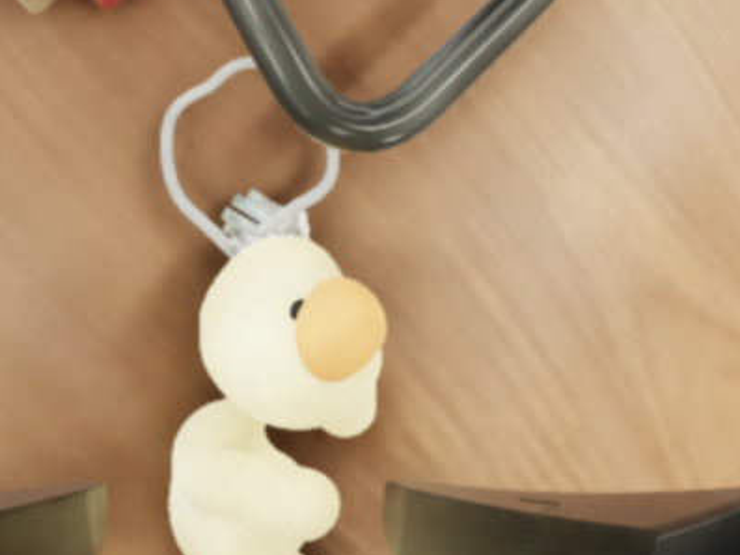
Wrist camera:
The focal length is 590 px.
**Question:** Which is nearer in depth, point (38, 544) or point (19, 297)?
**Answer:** Point (38, 544).

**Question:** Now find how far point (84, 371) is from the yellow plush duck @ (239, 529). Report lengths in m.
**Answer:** 0.049 m.

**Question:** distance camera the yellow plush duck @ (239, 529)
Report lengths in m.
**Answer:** 0.101 m.

